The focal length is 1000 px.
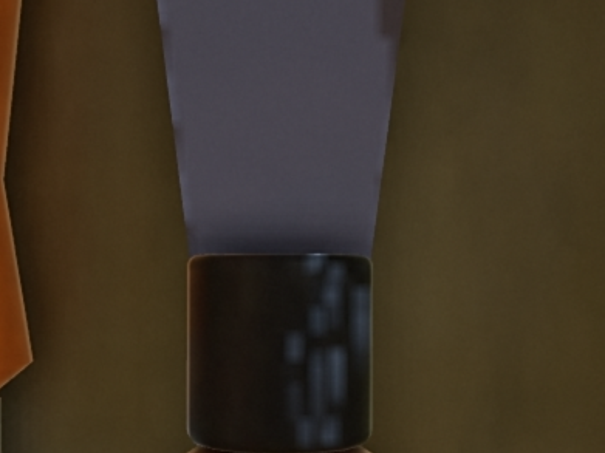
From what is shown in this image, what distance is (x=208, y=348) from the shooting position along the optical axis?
0.248 feet

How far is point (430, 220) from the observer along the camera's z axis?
118mm

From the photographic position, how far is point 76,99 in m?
0.118

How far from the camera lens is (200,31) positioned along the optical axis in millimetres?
84

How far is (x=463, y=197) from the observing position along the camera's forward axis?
0.119m

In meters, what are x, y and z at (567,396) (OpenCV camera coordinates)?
(0.031, 0.020, 0.117)

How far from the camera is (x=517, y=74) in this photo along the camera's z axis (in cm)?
12.0

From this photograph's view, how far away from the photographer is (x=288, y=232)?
0.082m

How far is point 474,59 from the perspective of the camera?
12.0 centimetres

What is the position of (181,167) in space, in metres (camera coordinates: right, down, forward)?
(-0.010, -0.005, 0.082)

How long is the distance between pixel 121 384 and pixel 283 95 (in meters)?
0.047

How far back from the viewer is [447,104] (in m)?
0.120

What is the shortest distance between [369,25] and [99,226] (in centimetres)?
4.7

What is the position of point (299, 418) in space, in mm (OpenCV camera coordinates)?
(0, 14, 73)

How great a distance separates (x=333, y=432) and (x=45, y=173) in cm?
5.8

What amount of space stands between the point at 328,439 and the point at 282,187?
0.021 meters
